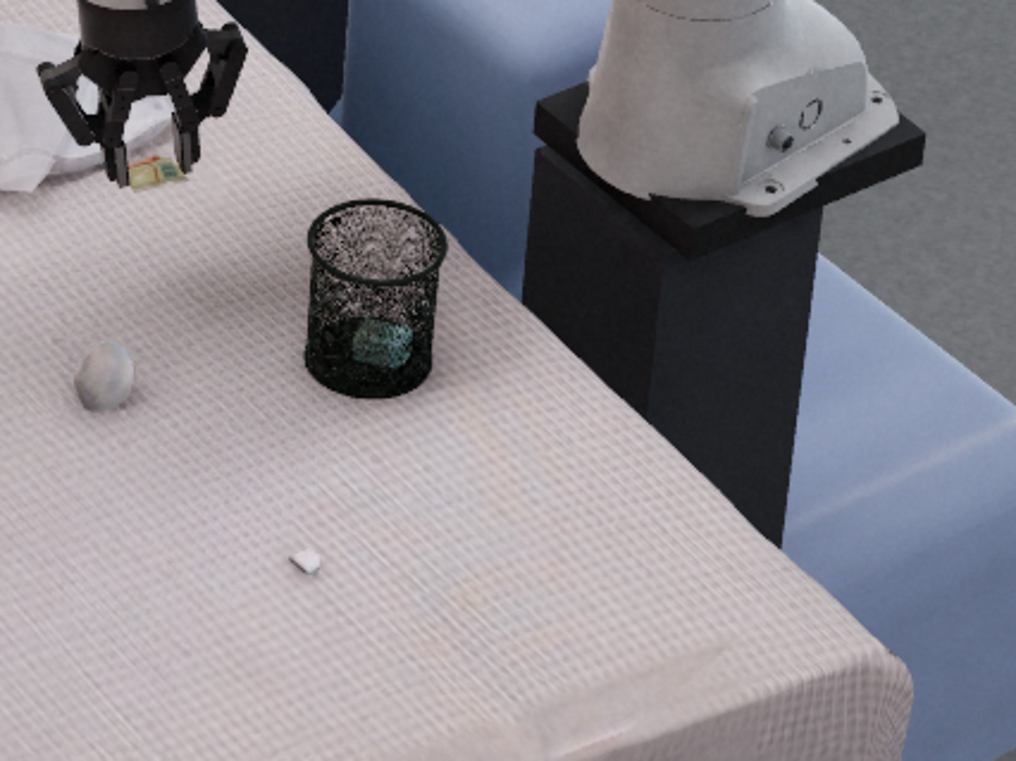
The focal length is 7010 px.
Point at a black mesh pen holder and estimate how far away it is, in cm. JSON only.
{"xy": [363, 378], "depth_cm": 450.4}
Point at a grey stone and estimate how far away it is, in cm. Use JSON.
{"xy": [113, 378], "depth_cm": 448.3}
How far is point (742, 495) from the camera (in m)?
4.86
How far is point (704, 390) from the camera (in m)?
4.76
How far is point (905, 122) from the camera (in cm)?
474.5
